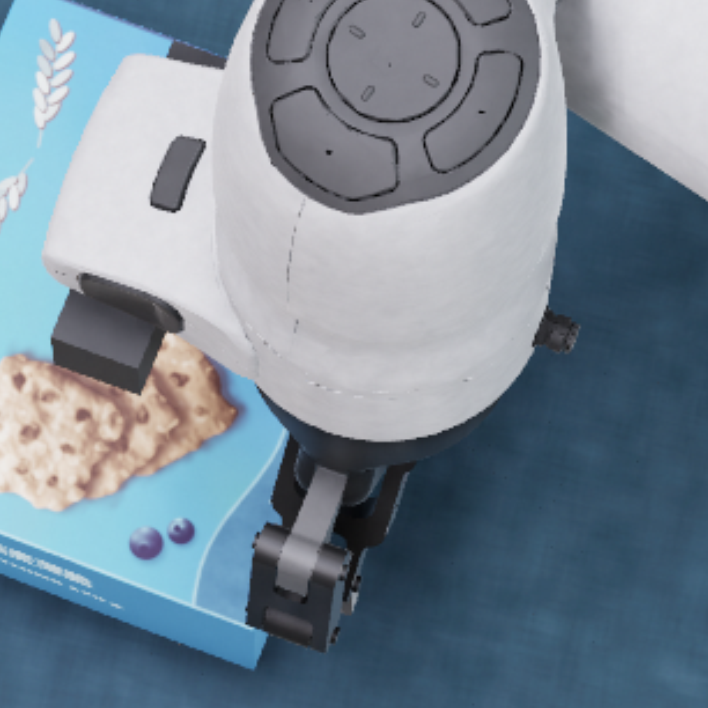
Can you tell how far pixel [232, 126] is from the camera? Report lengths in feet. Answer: Approximately 4.2 feet.
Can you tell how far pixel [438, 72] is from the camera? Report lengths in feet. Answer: Approximately 4.1 feet.
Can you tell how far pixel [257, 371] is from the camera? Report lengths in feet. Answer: Approximately 4.6 feet.
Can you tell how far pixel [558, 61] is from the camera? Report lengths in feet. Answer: Approximately 4.2 feet.
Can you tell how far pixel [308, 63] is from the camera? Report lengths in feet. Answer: Approximately 4.2 feet.
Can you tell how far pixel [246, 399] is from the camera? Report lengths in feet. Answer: Approximately 5.1 feet.
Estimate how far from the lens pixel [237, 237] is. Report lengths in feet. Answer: Approximately 4.3 feet.
